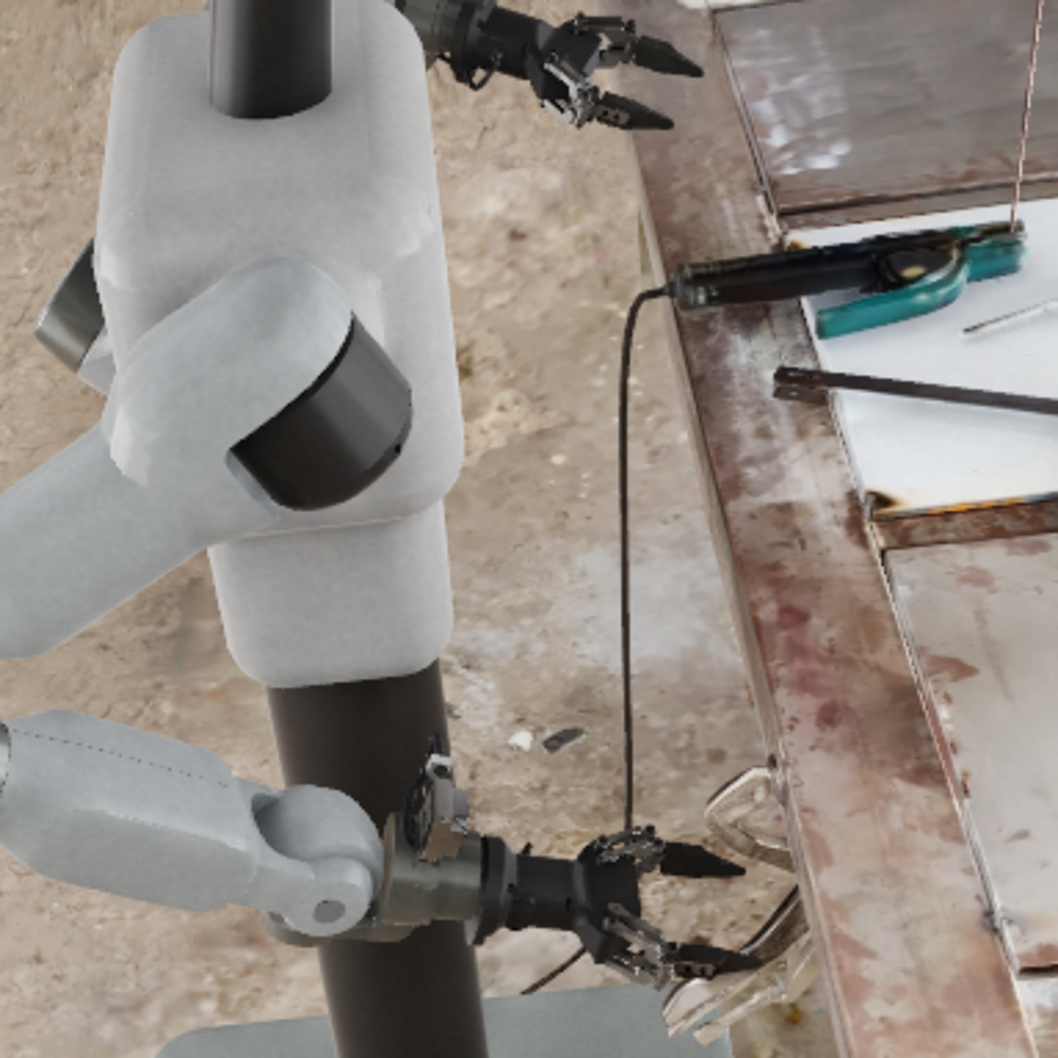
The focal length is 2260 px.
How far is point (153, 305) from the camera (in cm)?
126.0
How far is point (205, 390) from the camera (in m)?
1.173
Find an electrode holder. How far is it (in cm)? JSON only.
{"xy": [874, 261], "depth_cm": 182.2}
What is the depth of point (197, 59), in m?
1.372
